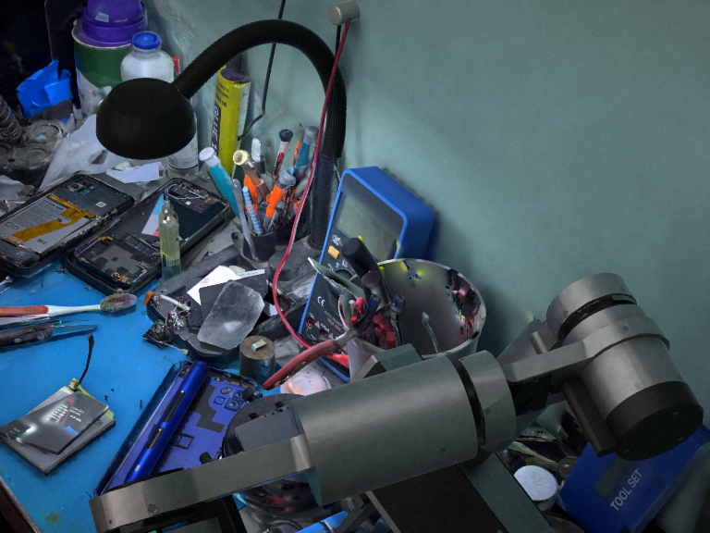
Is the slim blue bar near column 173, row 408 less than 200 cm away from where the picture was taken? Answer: yes
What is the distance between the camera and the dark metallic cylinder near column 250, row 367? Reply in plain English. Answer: Seen from the camera, the dark metallic cylinder near column 250, row 367 lies at a depth of 112.6 cm.
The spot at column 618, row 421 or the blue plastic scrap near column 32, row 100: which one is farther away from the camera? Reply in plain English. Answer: Seen from the camera, of the spot at column 618, row 421 and the blue plastic scrap near column 32, row 100 the further one is the blue plastic scrap near column 32, row 100.
